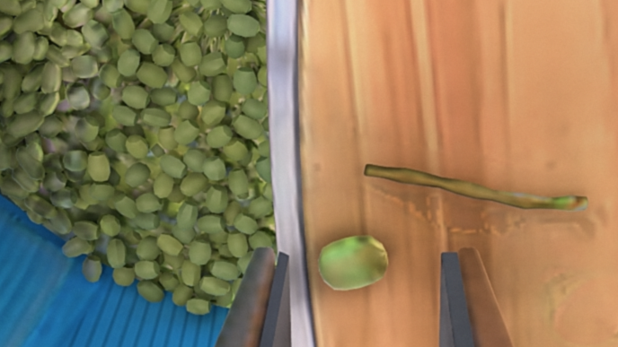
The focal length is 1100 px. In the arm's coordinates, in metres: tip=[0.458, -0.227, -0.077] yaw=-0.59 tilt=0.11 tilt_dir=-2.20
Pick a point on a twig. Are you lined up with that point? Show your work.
Twig: pixel (375, 171)
Going straight down, the gripper lands at: (366, 285)
Gap right in the picture ≈ 0.002 m
Gap up in the picture ≈ 0.023 m
Picture right, in the arm's axes = (cos(yaw), sin(yaw)) = (cos(-0.59), sin(-0.59)) = (0.831, -0.556)
Picture up, in the arm's axes = (-sin(yaw), cos(yaw)) = (0.556, 0.831)
Move = gap right * picture right + gap up * picture up = 0.002 * (0.831, -0.556) + 0.023 * (0.556, 0.831) = (0.014, 0.018) m
New position = tip + move = (0.458, -0.227) + (0.014, 0.018) = (0.472, -0.209) m
Distance to move = sqrt(0.014^2 + 0.018^2) = 0.023 m
Lined up (within 0.02 m)? 0.023 >= 0.02, so no
